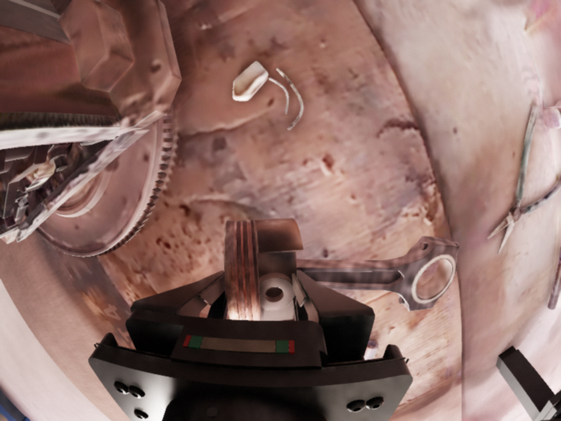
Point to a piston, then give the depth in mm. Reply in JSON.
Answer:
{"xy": [271, 270], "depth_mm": 144}

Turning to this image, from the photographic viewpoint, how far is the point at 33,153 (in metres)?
0.12

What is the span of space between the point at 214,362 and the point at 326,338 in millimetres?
41

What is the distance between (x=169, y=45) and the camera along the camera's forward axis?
13.2cm

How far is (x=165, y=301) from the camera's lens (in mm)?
88

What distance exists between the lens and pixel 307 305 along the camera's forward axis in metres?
0.11

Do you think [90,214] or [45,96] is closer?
[45,96]

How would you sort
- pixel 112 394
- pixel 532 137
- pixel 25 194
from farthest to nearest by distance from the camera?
pixel 532 137
pixel 25 194
pixel 112 394

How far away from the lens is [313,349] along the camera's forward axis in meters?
0.07

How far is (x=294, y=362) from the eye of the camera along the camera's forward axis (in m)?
0.06

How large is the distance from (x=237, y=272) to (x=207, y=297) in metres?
0.03

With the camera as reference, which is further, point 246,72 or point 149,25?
point 246,72

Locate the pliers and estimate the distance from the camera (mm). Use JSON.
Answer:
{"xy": [512, 218], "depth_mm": 226}

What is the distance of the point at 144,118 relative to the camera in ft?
0.46

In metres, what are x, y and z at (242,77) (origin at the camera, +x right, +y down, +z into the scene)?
(-0.033, -0.114, 0.198)

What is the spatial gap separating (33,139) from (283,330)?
0.13m

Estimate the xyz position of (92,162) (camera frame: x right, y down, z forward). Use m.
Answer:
(-0.145, -0.037, 0.159)

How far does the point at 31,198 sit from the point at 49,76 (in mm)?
222

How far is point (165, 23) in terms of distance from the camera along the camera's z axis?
12.8 cm
